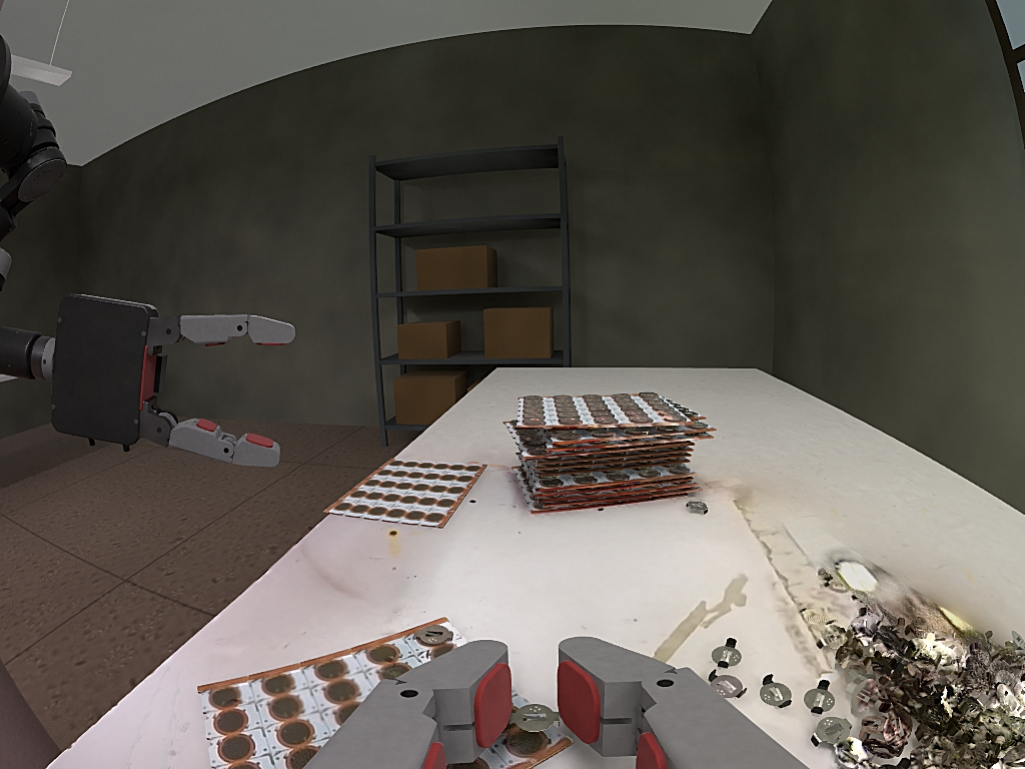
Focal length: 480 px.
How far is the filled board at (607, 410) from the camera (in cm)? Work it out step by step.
Actual size ≈ 14.8 cm
Edges: (517, 412), (676, 409)
Apparent size = sqrt((676 - 517)^2 + (412 - 409)^2) = 159 px
Depth = focal length * actual size / apparent size = 480 * 14.8 / 159 = 44.7 cm
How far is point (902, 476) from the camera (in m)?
0.40
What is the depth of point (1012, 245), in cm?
81.9
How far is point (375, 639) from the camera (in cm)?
23.9
